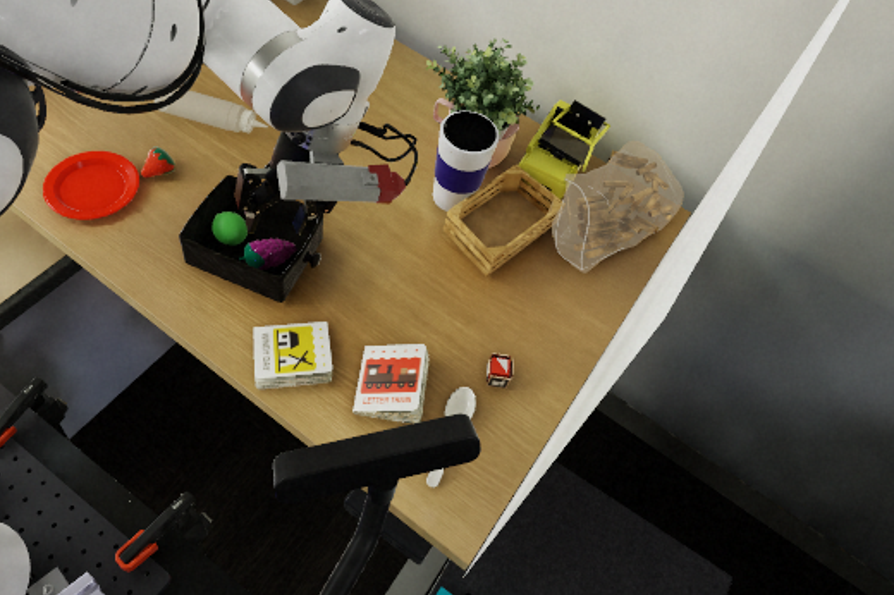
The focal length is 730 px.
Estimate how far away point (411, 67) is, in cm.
141.9
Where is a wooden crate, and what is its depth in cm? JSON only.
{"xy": [502, 205], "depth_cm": 123.3}
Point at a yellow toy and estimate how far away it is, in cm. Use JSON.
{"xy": [554, 136], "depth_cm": 124.0}
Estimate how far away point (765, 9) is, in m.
1.05
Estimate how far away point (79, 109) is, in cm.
123.2
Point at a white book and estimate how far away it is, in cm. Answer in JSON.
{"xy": [396, 370], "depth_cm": 98.9}
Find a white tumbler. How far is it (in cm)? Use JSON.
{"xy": [454, 165], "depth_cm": 111.0}
